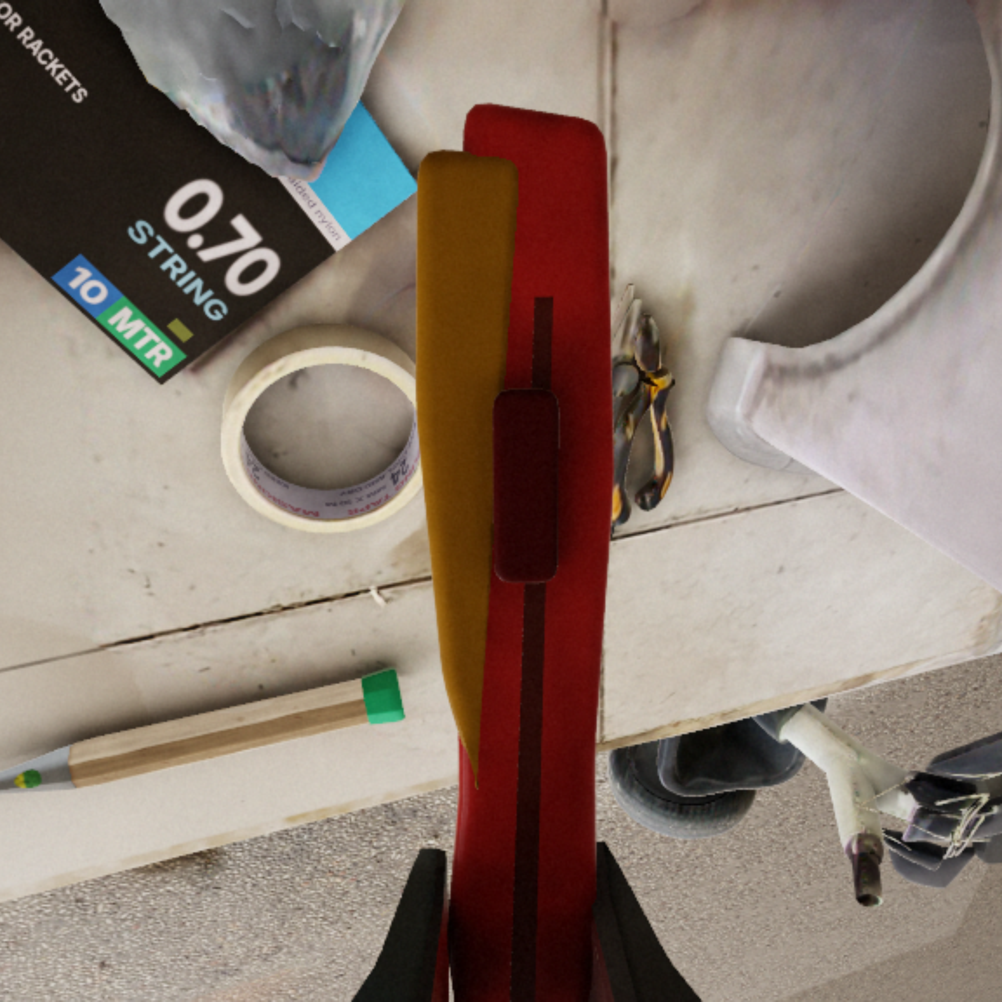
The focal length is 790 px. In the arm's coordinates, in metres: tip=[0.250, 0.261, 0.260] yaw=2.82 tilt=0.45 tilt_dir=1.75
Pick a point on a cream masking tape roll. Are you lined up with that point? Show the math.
Cream masking tape roll: pixel (367, 498)
Spot straight below the gripper: (371, 367)
Gap right in the image ≈ -0.007 m
Gap up in the image ≈ -0.071 m
Image right, in the arm's axes = (cos(yaw), sin(yaw)) = (cos(2.82), sin(2.82)) = (-0.949, 0.316)
Image up, in the arm's axes = (-sin(yaw), cos(yaw)) = (-0.316, -0.949)
Move = gap right * image right + gap up * image up = -0.007 * (-0.949, 0.316) + (-0.071) * (-0.316, -0.949) = (0.029, 0.065) m
Target = tip + move = (0.250, 0.261) + (0.029, 0.065) = (0.279, 0.326) m
Length of the move = sqrt(0.029^2 + 0.065^2) = 0.071 m
Lined up (within 0.02 m)? 0.071 >= 0.02, so no
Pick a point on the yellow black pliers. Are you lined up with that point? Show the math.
Yellow black pliers: pixel (661, 388)
Spot straight below the gripper: (371, 367)
Gap right in the image ≈ 0.136 m
Gap up in the image ≈ -0.033 m
Image right, in the arm's axes = (cos(yaw), sin(yaw)) = (cos(2.82), sin(2.82)) = (-0.949, 0.316)
Image up, in the arm's axes = (-sin(yaw), cos(yaw)) = (-0.316, -0.949)
Move = gap right * image right + gap up * image up = 0.136 * (-0.949, 0.316) + (-0.033) * (-0.316, -0.949) = (-0.119, 0.074) m
Target = tip + move = (0.250, 0.261) + (-0.119, 0.074) = (0.131, 0.335) m
Length of the move = sqrt((-0.119)^2 + 0.074^2) = 0.140 m
Lined up (within 0.02 m)? 0.140 >= 0.02, so no
